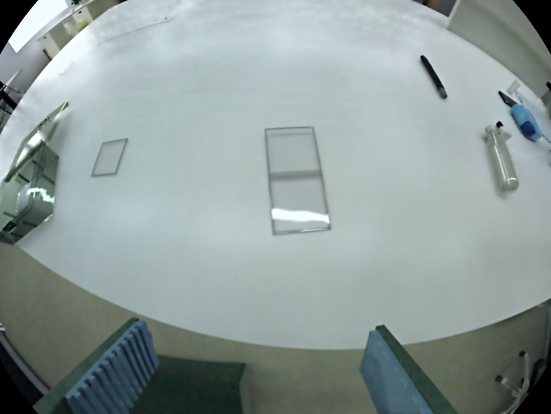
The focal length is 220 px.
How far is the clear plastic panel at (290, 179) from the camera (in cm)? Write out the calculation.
Actual size ~ 5.1 cm
Opposite edges: (268, 181), (323, 177)
Apparent size = sqrt((323 - 268)**2 + (181 - 177)**2) = 55 px
Depth = focal length * actual size / apparent size = 220 * 5.1 / 55 = 20.4 cm
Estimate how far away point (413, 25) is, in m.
0.38
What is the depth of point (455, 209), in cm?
19.0
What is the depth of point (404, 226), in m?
0.18
